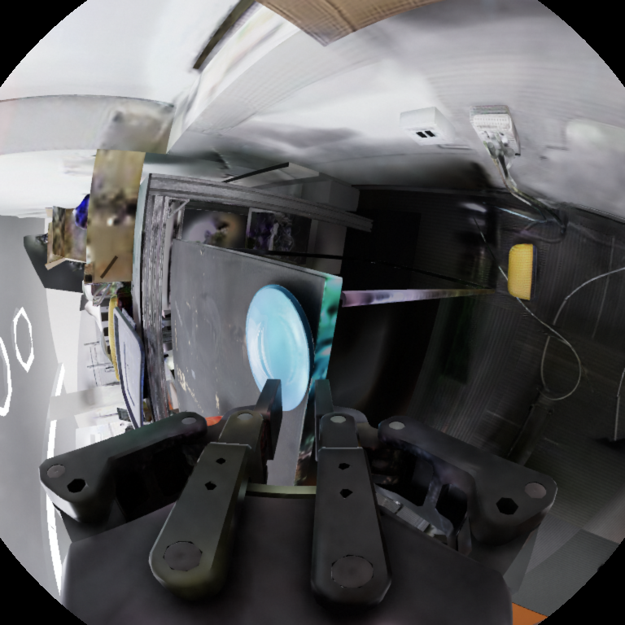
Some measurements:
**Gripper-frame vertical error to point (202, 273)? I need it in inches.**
Shift 2.8 in up.

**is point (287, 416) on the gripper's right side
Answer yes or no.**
no

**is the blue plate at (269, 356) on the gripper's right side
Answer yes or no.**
no

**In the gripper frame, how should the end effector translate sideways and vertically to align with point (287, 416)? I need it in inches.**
The in-plane displacement from the gripper axis to point (287, 416) amounts to 0.6 in left and 2.6 in down.

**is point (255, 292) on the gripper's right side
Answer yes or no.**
no

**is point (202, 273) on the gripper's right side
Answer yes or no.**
no

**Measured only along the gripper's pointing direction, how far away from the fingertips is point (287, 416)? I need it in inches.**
It's 3.8 in.

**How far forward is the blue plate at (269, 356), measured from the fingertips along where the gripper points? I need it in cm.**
Something like 9.5 cm.

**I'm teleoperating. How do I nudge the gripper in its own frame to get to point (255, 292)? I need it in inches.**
It's 1.9 in left, 1.8 in up and 5.3 in forward.

